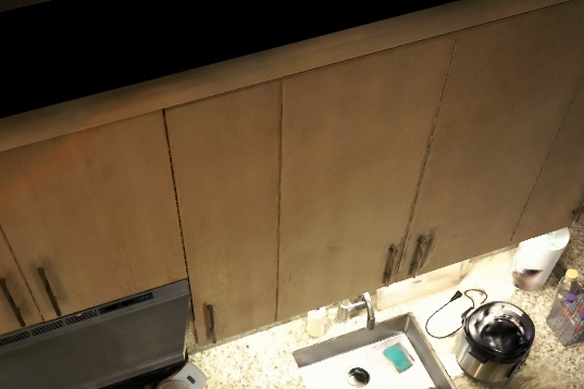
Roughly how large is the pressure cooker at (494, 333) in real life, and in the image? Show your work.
Physical size ≈ 30.7 cm
Edge pixels: (486, 382), (501, 301)
Size in the image = √((501 − 486)² + (382 − 301)²) = 82 px
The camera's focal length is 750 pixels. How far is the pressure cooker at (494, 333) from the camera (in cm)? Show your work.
Distance from the camera = focal length × physical size / size in the image = 750 × 30.7 / 82 = 280.8 cm
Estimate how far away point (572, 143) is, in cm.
212.3
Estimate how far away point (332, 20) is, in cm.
151.6
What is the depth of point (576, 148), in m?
2.15
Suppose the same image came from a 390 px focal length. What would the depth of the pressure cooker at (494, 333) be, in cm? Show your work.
Distance from the camera = focal length × physical size / size in the image = 390 × 30.7 / 82 = 146.0 cm
